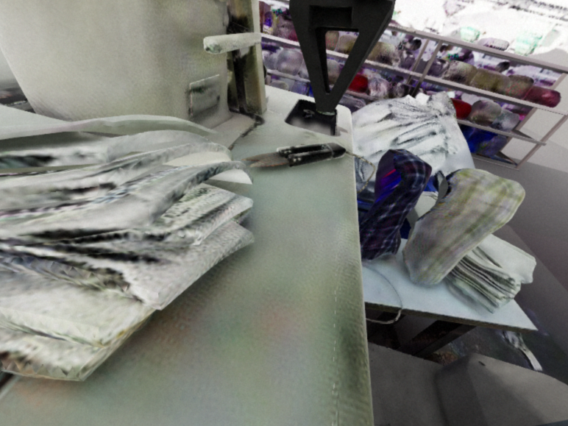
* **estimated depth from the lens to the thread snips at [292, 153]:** 8.0 in
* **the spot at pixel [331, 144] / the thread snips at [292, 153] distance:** 1.8 in
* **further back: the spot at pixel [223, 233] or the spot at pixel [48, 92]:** the spot at pixel [48, 92]
